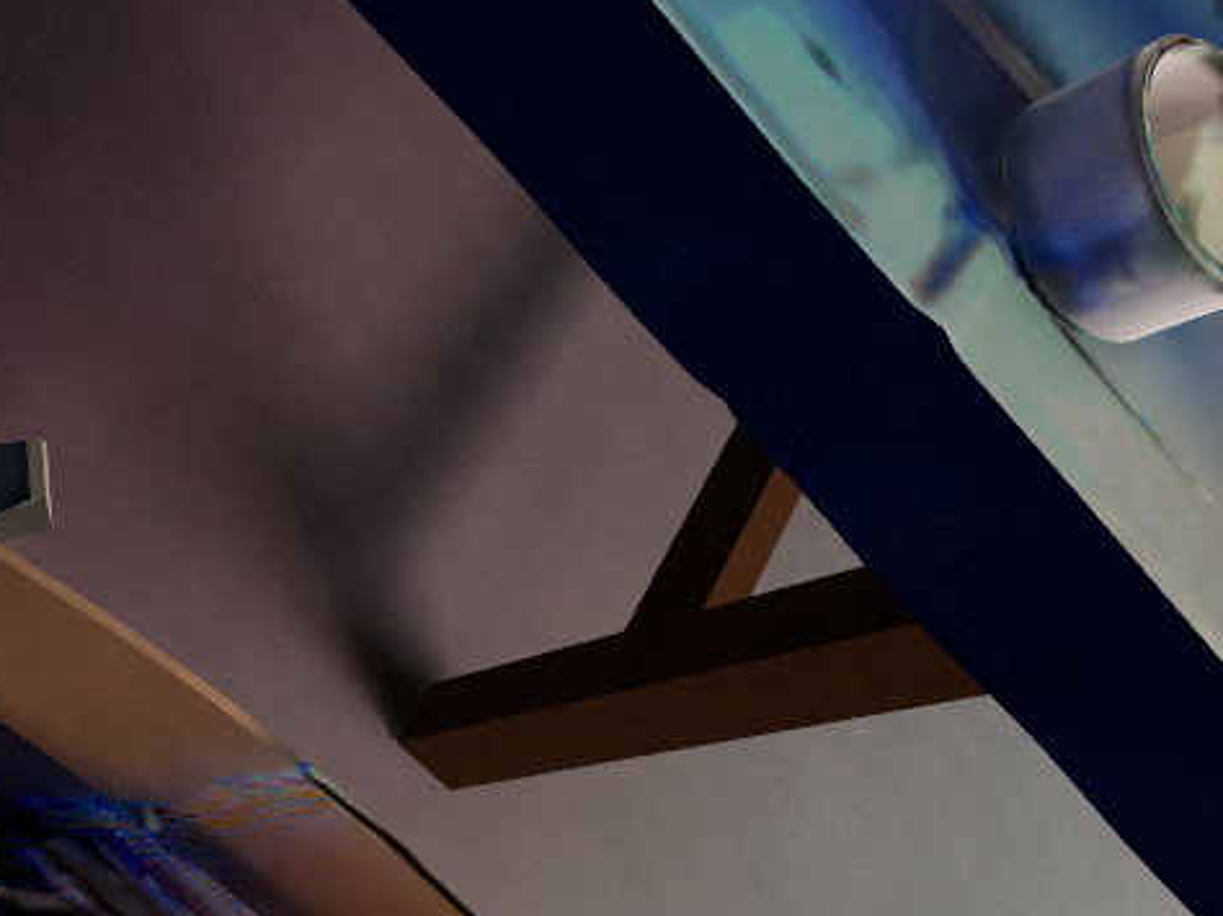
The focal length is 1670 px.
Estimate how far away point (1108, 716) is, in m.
0.362
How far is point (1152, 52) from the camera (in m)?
0.299
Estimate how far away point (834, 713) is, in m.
0.733
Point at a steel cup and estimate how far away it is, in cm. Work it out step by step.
Pixel: (1188, 233)
Edge pixels: (1091, 74), (1210, 311)
Apparent size = sqrt((1210 - 1091)^2 + (311 - 74)^2) = 265 px
Actual size: about 4.9 cm
Distance = focal length * actual size / apparent size = 1670 * 4.9 / 265 = 30.9 cm
